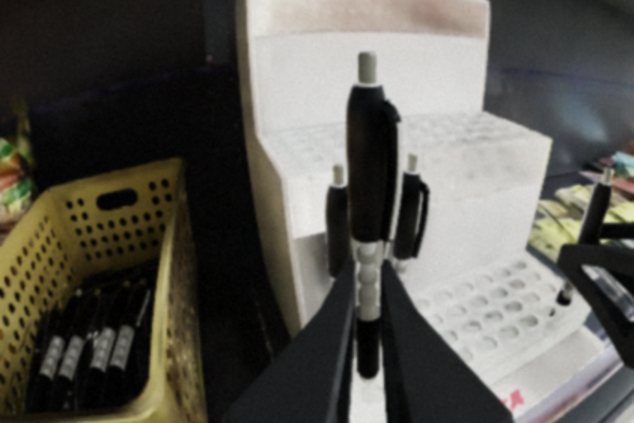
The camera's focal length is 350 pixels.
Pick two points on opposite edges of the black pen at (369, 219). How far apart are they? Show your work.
Actual size ≈ 1.5 cm
Opposite edges: (349, 220), (397, 218)
Size in the image = √((397 - 349)² + (220 - 218)²) = 48 px
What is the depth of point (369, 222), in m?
0.105
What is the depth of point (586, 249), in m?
0.167
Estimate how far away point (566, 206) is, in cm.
48.8
